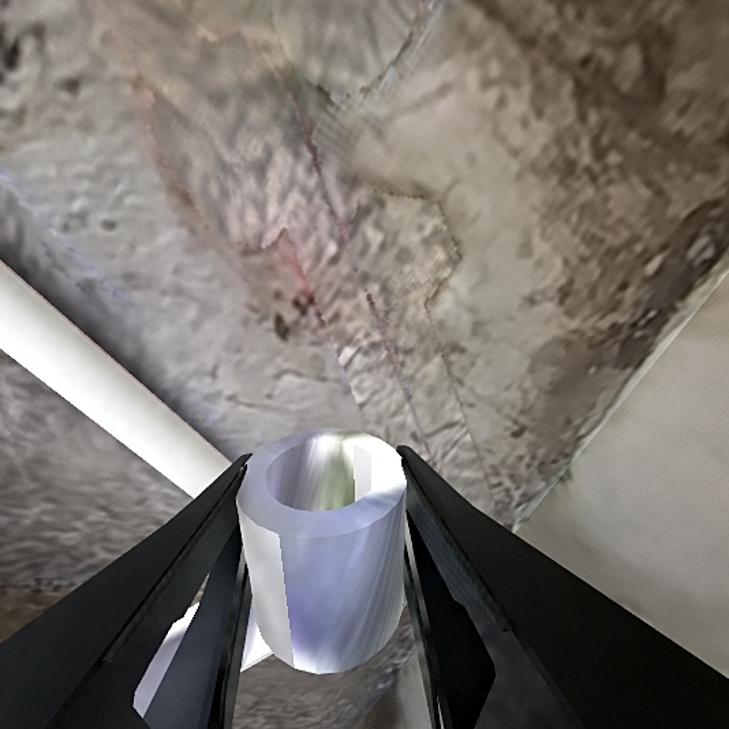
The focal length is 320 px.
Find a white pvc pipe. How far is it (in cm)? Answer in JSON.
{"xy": [38, 335], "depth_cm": 15.5}
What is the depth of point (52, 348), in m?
0.158
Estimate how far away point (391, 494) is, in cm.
7.5
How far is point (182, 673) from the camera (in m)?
0.067
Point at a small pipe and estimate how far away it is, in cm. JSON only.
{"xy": [351, 561], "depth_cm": 6.8}
